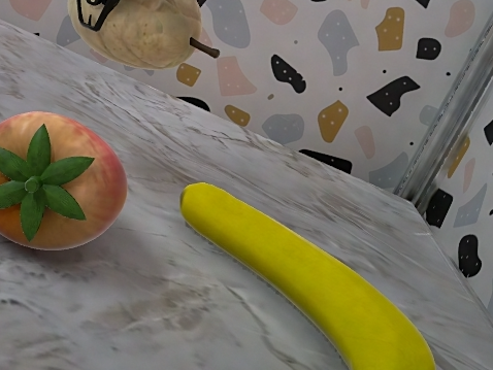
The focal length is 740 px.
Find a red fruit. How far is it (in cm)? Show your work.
Location: (70, 196)
Opposite edges: (18, 243), (78, 122)
Apparent span = √((78 − 18)² + (243 − 122)²) = 135 px
Physical span ≈ 5.0 cm
Distance = focal length × physical span / apparent span = 740 × 5.0 / 135 = 27.4 cm
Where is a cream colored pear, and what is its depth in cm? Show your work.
Location: (142, 38)
Opposite edges: (81, 38), (196, 0)
Apparent span = √((196 − 81)² + (38 − 0)²) = 121 px
Physical span ≈ 6.4 cm
Distance = focal length × physical span / apparent span = 740 × 6.4 / 121 = 39.1 cm
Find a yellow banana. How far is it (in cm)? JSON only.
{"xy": [355, 314], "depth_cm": 30.2}
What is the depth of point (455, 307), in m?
0.431
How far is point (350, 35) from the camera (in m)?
0.682
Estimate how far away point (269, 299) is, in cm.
33.5
